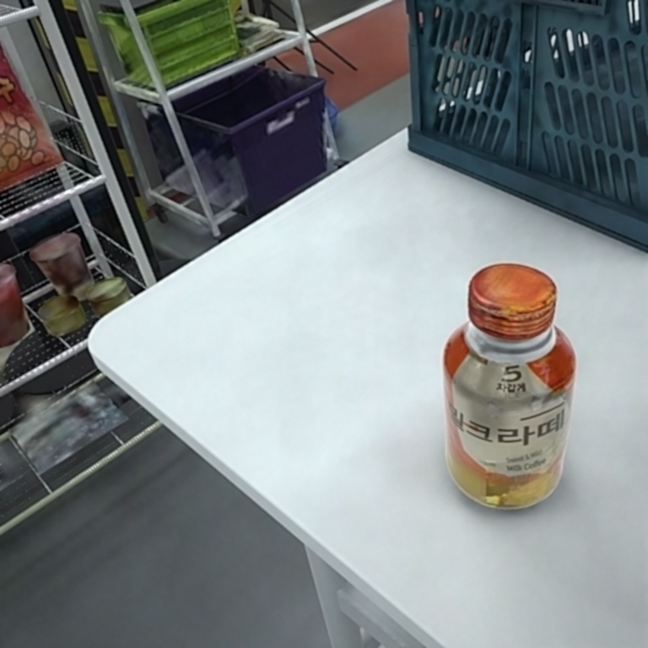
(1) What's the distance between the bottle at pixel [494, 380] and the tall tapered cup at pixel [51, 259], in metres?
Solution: 1.15m
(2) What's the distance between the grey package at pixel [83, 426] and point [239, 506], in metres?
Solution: 0.37m
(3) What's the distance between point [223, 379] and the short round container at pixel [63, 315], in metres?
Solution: 0.88m
